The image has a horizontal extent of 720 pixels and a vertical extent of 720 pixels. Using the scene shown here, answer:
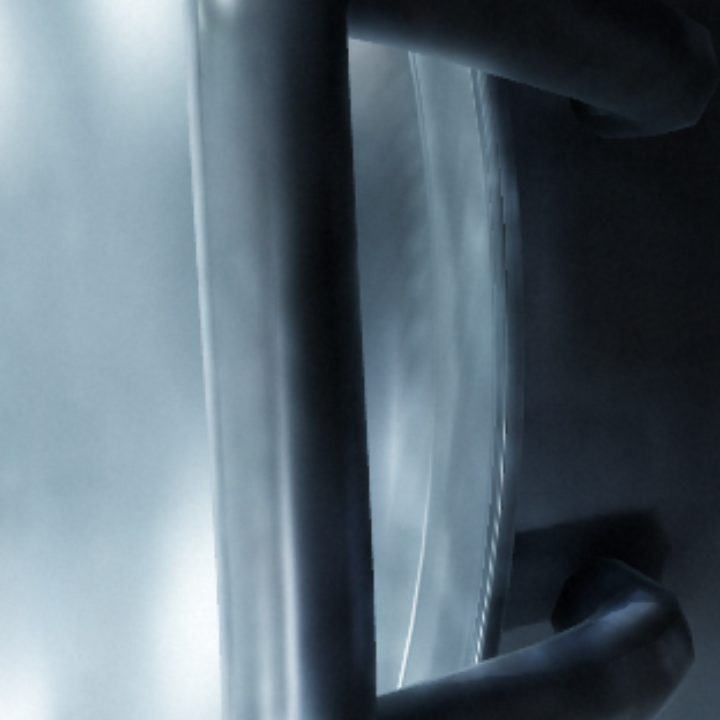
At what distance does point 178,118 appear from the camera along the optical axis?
0.220m

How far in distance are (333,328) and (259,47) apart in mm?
30

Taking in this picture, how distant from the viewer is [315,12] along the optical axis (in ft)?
0.508

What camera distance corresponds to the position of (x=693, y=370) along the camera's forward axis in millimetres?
245

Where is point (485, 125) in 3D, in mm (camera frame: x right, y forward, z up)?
(17, 201, 32)

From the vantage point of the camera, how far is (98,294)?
22.7cm

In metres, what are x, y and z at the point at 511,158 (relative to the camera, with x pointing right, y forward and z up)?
(0.021, 0.201, 0.028)

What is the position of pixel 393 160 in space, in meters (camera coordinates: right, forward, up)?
(0.005, 0.213, 0.028)

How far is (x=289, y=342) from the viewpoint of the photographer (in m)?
0.157

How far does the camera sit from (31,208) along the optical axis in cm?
23.4

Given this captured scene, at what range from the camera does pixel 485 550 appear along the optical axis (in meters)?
0.207

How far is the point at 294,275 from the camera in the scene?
0.157m

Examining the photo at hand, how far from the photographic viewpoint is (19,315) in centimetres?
23.7
